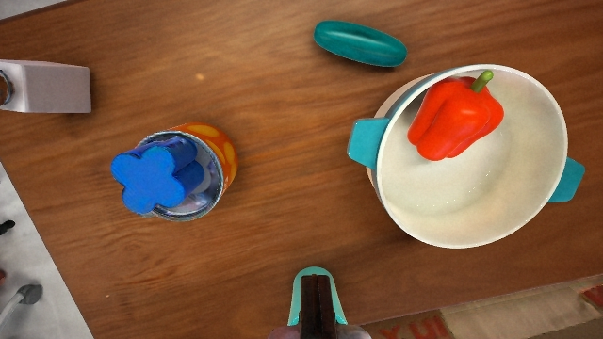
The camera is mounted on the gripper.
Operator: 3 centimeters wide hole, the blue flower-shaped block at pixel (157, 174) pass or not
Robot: No
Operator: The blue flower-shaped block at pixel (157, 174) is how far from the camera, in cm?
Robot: 17.0 centimeters
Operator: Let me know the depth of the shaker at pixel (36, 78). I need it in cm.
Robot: 19.1 centimeters
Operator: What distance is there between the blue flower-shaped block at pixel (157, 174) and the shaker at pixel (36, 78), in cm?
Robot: 10.8 centimeters
